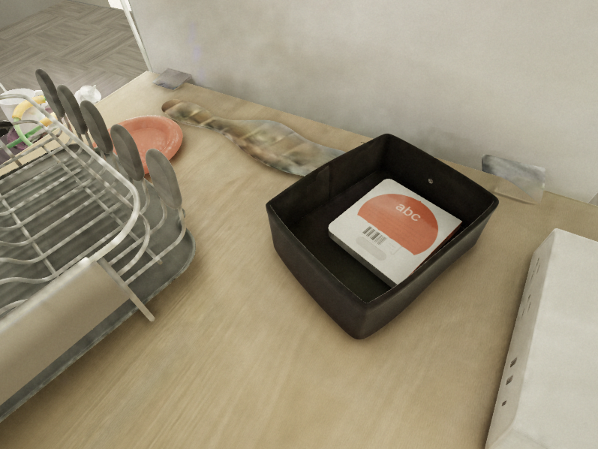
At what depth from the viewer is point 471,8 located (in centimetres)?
33.6

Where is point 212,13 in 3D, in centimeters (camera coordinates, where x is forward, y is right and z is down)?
(48.3, -12.8, -31.2)

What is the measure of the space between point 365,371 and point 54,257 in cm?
32.1

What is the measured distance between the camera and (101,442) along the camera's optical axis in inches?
10.76

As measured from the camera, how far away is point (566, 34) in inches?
12.51

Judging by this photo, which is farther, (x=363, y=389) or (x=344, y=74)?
(x=344, y=74)

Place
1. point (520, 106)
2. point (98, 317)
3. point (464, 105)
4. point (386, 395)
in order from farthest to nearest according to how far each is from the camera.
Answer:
point (464, 105) > point (520, 106) > point (386, 395) > point (98, 317)

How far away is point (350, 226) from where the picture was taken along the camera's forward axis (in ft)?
1.17

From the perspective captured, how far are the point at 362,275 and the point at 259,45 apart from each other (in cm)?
36.1

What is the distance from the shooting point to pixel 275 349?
0.31 meters

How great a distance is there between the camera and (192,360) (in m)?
0.31

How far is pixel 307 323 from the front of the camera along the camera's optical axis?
0.32 meters

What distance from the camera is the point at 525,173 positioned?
40.9 centimetres

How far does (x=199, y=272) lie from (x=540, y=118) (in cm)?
39.7

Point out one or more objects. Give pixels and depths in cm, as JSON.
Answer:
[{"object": "black box", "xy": [329, 288], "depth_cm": 28.7}, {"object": "board book", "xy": [377, 230], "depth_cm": 35.1}, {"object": "dish rack", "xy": [84, 295], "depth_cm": 24.1}]

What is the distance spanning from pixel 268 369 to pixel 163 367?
92mm

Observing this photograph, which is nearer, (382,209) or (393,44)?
(382,209)

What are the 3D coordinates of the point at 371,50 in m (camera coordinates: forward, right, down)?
(0.412, 0.086, -0.212)
